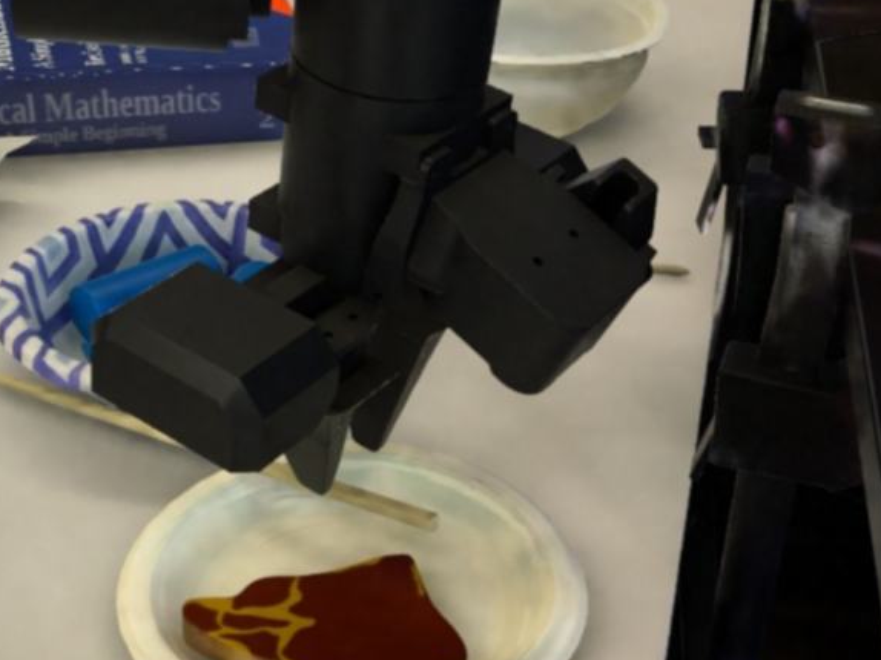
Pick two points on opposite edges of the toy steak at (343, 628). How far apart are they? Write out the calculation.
True size ≈ 8.6 cm
Edges: (182, 628), (454, 628)
Apparent size = 454 − 182 = 272 px
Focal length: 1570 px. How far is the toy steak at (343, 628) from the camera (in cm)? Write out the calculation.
Depth = focal length × true size ÷ apparent size = 1570 × 8.6 ÷ 272 = 49.6 cm
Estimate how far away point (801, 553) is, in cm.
172.1
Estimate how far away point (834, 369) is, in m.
0.481
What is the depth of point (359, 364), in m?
0.469
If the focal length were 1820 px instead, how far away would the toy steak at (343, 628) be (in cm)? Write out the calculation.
Depth = focal length × true size ÷ apparent size = 1820 × 8.6 ÷ 272 = 57.5 cm
